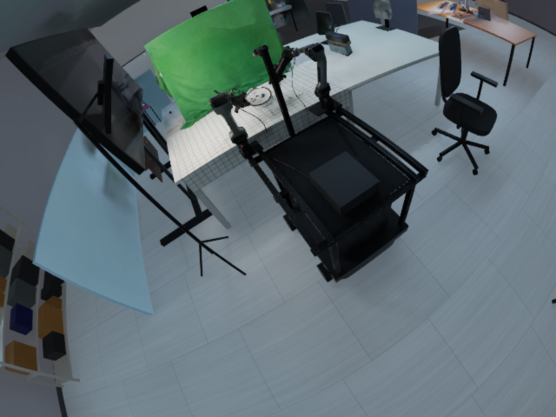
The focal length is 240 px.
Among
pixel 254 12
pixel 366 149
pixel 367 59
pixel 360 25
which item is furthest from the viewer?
pixel 360 25

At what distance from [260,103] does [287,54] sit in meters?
0.374

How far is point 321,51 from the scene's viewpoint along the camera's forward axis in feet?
3.748

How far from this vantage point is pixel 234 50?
1.606 m

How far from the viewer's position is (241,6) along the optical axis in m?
1.368

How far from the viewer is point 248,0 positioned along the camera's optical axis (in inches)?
53.16

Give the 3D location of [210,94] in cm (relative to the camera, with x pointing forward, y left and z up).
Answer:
(178.3, 54.5, 92.4)

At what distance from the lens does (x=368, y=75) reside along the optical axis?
1590mm

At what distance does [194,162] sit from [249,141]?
39.5 centimetres

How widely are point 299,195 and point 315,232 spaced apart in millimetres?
481

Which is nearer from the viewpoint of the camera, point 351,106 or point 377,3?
point 351,106

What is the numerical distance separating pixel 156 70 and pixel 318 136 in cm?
128.1

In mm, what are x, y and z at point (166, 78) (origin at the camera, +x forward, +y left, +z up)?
(1514, 831, 966)

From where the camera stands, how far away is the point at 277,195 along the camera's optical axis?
1216mm

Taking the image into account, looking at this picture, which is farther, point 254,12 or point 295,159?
point 254,12

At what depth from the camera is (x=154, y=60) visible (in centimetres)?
137.0

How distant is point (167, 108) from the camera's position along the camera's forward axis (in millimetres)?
2262

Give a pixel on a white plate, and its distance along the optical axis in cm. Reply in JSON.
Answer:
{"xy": [256, 97], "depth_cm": 152.2}
